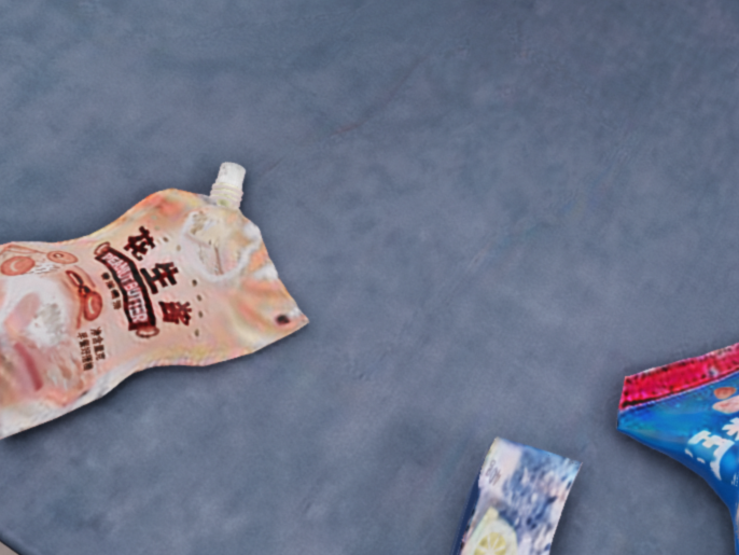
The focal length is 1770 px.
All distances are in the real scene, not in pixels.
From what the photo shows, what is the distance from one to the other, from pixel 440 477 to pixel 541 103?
243 millimetres

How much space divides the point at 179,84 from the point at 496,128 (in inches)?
7.66

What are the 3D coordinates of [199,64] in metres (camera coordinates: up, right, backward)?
(0.130, -0.103, -1.080)

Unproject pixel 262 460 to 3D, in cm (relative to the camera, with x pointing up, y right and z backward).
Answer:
(-10.4, -6.1, -101.0)

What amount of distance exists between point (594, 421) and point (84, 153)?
0.341 m

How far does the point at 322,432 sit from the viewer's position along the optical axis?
1018 mm

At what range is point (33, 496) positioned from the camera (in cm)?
99.4

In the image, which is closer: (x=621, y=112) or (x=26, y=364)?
(x=26, y=364)

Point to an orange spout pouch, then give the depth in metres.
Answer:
[222, 301], 1.025 metres

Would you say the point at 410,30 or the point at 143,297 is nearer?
the point at 143,297

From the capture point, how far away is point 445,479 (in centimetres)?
101.6

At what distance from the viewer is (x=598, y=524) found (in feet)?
3.331

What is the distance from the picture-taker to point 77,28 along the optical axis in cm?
108.0

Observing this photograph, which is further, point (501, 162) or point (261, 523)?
point (501, 162)

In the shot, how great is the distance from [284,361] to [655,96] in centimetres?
28.6

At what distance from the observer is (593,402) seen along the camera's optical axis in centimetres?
103.7

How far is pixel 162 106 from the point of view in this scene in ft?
3.510

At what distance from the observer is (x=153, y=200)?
1040 millimetres
